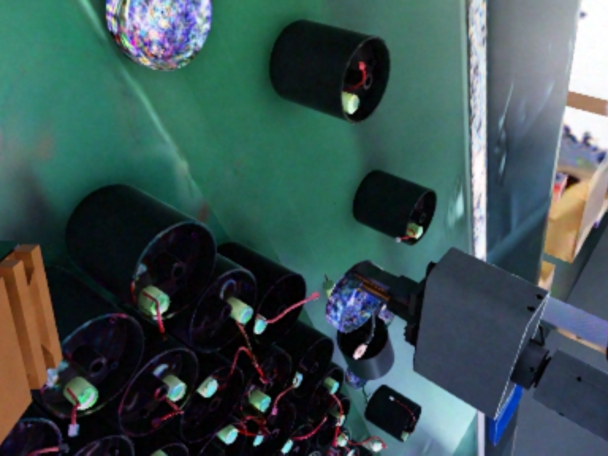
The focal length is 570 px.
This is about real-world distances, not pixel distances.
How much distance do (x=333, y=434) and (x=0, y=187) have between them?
1.846 feet

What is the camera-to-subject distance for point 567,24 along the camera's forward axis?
3.930 ft

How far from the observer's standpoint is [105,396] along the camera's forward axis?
395mm

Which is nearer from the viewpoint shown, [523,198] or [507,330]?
[507,330]

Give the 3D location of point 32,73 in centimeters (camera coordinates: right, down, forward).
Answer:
(-16.6, -9.4, 35.1)

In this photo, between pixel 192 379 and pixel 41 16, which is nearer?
pixel 41 16

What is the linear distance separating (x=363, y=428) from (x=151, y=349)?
78.3cm

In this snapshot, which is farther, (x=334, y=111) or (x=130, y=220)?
(x=334, y=111)

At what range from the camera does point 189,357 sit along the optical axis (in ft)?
1.508

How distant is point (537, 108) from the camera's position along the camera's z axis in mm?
1256

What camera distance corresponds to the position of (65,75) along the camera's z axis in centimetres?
36.8

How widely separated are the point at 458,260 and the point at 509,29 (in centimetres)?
64.5

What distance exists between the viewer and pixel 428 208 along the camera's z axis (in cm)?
73.5

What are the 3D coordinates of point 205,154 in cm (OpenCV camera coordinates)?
(-8.5, -6.3, 49.2)

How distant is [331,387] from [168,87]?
0.431 metres

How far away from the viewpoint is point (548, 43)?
3.754 ft

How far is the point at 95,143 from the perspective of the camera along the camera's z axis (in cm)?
40.5
